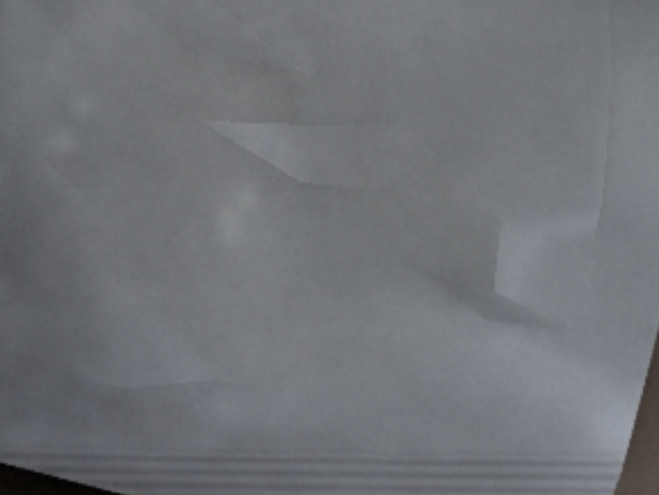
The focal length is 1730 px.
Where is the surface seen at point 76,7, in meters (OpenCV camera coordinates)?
(-0.018, -0.017, 0.126)

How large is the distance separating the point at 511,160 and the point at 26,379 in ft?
0.152

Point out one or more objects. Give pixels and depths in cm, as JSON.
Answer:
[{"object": "silvery-grey wrapper", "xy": [429, 158], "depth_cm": 13.1}]

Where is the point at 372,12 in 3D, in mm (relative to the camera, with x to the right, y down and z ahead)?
(3, -17, 125)

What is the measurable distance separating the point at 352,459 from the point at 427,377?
1.3 cm

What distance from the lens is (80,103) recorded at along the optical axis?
0.428 feet

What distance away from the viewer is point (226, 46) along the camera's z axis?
0.416 ft

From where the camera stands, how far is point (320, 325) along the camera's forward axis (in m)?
0.141

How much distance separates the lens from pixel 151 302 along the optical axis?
13.9 centimetres

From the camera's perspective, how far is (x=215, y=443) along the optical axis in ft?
0.501

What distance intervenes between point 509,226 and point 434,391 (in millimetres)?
19

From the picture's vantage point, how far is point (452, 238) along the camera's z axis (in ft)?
0.446

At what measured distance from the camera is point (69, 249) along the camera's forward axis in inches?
5.41

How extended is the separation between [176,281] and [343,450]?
0.026 metres

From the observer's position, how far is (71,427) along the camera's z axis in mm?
152
